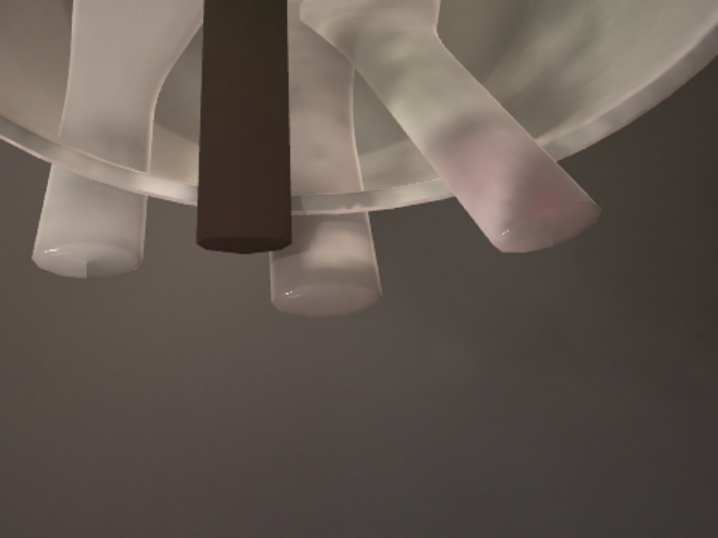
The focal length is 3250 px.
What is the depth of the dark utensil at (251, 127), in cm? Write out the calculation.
True size ≈ 1.3 cm
Endpoints: (200, 127), (290, 127)
Size in the image = 290 - 200 = 90 px
Depth = focal length * true size / size in the image = 3250 * 1.3 / 90 = 46.9 cm
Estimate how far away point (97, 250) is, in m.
0.466
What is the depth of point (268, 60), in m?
0.491
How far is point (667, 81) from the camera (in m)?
0.485
